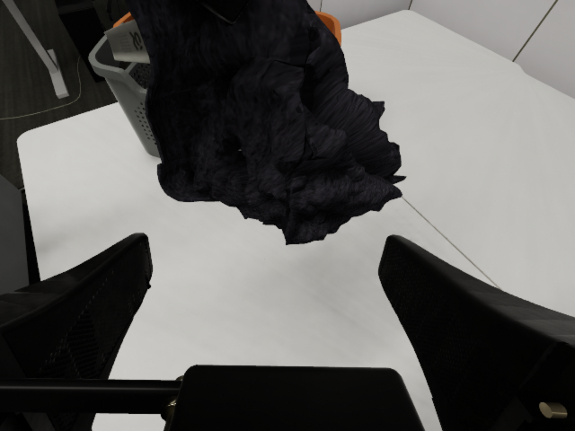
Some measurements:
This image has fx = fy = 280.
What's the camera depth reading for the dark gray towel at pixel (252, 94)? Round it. Looking through the camera, the dark gray towel at pixel (252, 94) is about 15 cm away.
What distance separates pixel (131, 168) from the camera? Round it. In this image, the depth of pixel (131, 168) is roughly 55 cm.
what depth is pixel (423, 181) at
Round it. The depth of pixel (423, 181) is 57 cm.
